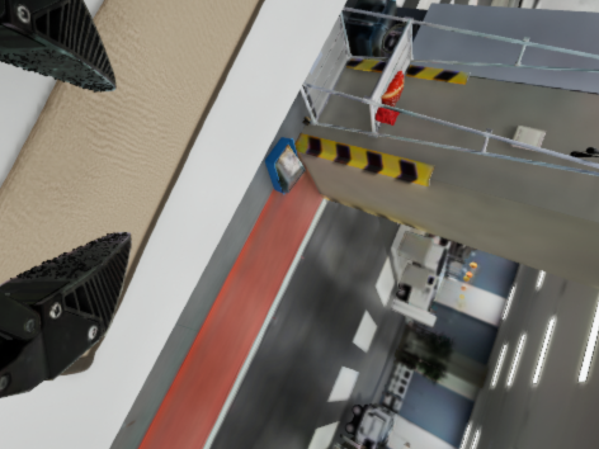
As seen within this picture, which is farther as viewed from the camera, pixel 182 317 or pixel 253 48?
pixel 182 317

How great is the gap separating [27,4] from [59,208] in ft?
0.789

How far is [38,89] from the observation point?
26.1 centimetres

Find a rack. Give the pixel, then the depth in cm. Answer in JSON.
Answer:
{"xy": [322, 89], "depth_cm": 198.5}

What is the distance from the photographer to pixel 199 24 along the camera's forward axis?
0.370 meters

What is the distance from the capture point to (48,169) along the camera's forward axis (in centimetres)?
28.5

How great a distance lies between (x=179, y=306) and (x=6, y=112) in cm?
32.2

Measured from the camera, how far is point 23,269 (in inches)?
11.67

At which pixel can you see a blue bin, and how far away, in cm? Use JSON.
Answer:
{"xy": [268, 160], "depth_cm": 213.0}

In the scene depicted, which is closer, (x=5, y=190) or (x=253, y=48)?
(x=5, y=190)

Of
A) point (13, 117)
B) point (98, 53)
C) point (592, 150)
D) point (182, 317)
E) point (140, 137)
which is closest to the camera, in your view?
point (98, 53)

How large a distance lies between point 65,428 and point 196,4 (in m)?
0.451

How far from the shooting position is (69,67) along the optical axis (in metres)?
0.138

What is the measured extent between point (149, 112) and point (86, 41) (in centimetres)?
22.8

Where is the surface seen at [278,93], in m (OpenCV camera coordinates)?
(-0.032, -0.187, 0.544)

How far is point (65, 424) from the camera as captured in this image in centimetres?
40.2

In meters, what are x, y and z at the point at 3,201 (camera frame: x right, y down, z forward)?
(-0.215, -0.017, 0.263)

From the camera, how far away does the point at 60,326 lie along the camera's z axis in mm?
120

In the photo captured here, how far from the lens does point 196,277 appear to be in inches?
20.44
